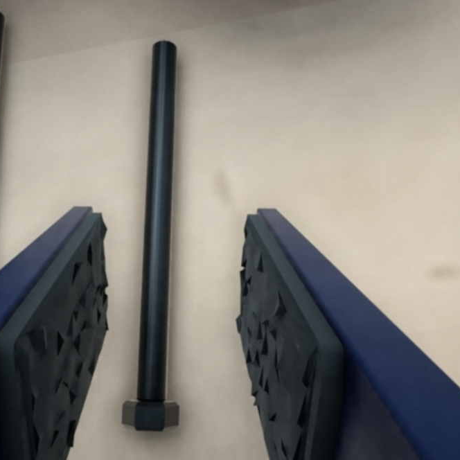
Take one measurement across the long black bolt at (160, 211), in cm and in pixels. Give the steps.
Actual span ≈ 9.8 cm
Edge pixels: (149, 430), (170, 41)
Span in the image = √((170 − 149)² + (430 − 41)²) = 390 px
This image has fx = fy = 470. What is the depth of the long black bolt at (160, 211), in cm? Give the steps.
Depth = focal length × actual span ÷ span in the image = 470 × 9.8 ÷ 390 = 11.8 cm
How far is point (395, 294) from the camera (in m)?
0.117
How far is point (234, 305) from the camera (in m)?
0.117
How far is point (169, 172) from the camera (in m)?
0.117
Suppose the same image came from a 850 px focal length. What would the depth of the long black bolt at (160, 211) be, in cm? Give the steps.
Depth = focal length × actual span ÷ span in the image = 850 × 9.8 ÷ 390 = 21.4 cm
